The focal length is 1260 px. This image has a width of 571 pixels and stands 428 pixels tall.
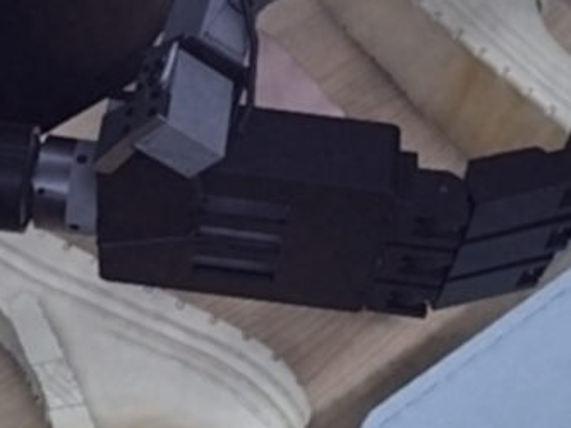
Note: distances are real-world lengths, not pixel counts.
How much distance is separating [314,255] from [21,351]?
0.30m

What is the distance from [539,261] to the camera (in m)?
0.62

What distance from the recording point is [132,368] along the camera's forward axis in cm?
73.5

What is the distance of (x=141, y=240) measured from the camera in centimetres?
57.1

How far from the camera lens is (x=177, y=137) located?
0.50 metres

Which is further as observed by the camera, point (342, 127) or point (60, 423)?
point (60, 423)

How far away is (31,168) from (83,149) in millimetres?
25

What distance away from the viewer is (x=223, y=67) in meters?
0.53

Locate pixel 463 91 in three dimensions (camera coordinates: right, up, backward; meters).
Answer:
(0.128, 0.088, -0.909)

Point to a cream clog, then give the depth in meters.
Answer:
(54, 314), 0.749 meters

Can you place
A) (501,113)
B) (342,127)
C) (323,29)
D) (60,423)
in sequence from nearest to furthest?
1. (342,127)
2. (60,423)
3. (501,113)
4. (323,29)

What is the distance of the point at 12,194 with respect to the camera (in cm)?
56.1

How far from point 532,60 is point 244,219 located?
37.9 cm

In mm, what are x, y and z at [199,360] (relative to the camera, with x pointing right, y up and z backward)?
(-50, -85, -737)

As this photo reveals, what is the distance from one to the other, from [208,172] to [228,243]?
2.42 inches

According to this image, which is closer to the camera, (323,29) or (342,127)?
(342,127)

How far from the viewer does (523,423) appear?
0.68 metres

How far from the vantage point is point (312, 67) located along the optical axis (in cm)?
96.8
